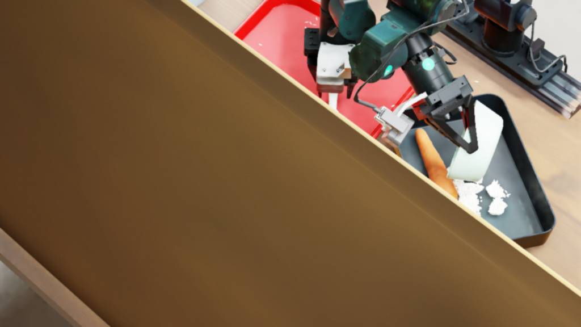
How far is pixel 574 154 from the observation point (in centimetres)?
238.7

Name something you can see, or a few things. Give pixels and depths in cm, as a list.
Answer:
- green bowl (494, 126): 219.4 cm

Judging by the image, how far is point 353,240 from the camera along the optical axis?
1.496 m

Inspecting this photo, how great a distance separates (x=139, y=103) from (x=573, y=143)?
947 mm

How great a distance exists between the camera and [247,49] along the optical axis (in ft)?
4.690

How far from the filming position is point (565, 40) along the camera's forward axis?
139.84 inches

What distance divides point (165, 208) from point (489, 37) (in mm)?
839

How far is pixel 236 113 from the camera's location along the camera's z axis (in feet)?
4.969

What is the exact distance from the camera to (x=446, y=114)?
2.156m

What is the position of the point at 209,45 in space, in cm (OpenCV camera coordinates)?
(-7.7, -11.2, 147.9)

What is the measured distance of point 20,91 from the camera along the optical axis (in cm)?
190.1

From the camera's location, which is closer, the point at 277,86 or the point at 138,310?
the point at 277,86

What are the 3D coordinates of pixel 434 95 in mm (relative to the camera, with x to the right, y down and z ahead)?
(197, -92, 2125)

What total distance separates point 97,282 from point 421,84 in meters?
0.520

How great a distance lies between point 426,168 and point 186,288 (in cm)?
58.1

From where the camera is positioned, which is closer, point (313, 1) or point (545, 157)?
point (545, 157)

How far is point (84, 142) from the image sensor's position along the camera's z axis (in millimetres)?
1847
